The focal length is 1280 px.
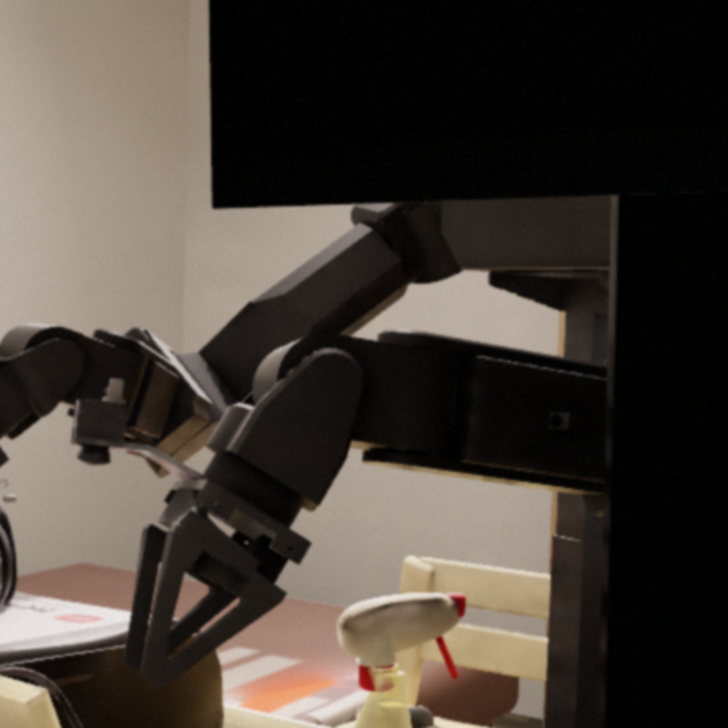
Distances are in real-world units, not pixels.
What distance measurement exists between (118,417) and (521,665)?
4.739ft

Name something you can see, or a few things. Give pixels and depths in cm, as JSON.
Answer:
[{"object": "pale wooden bar", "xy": [20, 722], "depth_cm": 51.6}]

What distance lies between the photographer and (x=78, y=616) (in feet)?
2.935

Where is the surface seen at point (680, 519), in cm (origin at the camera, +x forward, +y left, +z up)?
(46.9, -11.7, -5.8)

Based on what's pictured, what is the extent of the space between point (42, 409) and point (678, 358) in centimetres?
67.0

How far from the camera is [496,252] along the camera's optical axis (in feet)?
4.200

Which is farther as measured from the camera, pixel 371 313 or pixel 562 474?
pixel 371 313

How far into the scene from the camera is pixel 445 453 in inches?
28.63

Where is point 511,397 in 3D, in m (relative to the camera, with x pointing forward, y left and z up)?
(0.735, -0.085, -0.019)

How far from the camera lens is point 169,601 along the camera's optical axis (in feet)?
2.132

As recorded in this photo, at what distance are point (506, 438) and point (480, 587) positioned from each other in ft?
4.394

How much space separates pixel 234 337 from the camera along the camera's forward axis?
4.485ft

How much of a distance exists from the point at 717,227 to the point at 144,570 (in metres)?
0.392

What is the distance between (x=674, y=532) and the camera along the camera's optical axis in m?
0.468

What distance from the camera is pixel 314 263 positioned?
1369 millimetres

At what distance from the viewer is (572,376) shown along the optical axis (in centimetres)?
74.9
